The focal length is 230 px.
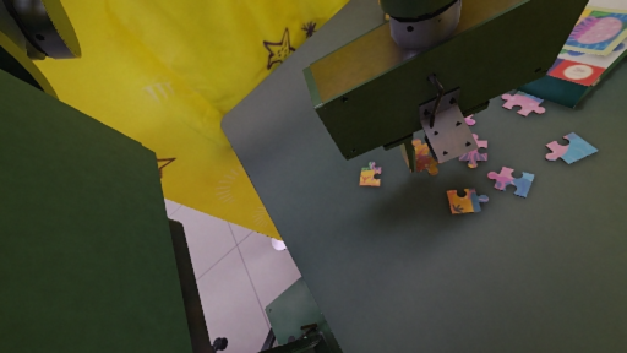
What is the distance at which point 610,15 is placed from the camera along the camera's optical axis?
269 mm

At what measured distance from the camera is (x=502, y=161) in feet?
0.936

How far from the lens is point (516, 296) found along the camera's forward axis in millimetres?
230

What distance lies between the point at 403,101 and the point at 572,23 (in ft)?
0.320

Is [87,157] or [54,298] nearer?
[54,298]

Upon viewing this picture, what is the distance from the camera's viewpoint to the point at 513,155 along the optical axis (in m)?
0.283

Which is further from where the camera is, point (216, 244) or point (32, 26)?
point (216, 244)

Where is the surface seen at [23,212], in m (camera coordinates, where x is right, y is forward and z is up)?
(-0.096, 0.077, -0.012)

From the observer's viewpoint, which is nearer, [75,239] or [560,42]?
[75,239]

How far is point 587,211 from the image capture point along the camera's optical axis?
234mm

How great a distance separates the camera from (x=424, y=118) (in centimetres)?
17.2

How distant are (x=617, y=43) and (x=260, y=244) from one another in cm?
130.0

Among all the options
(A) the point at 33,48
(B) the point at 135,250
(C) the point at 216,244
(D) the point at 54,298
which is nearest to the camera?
(D) the point at 54,298

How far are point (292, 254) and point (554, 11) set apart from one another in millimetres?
346

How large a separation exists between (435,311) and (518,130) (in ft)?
0.803

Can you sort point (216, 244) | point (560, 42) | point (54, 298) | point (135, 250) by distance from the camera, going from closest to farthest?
1. point (54, 298)
2. point (135, 250)
3. point (560, 42)
4. point (216, 244)

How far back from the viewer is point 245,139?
1.698ft

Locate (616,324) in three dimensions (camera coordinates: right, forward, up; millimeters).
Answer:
(258, 197, -126)

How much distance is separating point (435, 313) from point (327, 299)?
0.411ft

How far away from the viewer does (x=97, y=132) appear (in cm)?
13.4

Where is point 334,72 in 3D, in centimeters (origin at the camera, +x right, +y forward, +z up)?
(1.4, 15.0, 6.7)

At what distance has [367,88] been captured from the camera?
140mm

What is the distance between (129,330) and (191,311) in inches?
1.29
